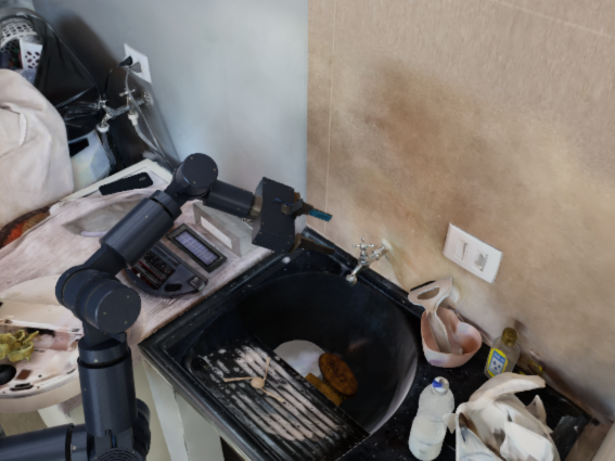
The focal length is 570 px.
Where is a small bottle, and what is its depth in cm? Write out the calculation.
Position in the image: (498, 358)
Endpoints: (488, 354), (513, 366)
Apparent size = sqrt((513 - 488)^2 + (366 - 354)^2) = 28 px
True size ≈ 5.6 cm
Distance from the camera = focal length * true size / apparent size = 570 * 5.6 / 28 = 114.0 cm
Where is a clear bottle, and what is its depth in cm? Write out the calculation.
Position in the image: (424, 431)
Endpoints: (414, 418), (446, 428)
Apparent size = sqrt((446 - 414)^2 + (428 - 418)^2) = 34 px
True size ≈ 5.8 cm
Distance from the camera = focal length * true size / apparent size = 570 * 5.8 / 34 = 97.2 cm
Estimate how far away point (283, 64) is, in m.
1.308
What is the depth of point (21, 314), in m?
1.254
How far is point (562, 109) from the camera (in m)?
0.880
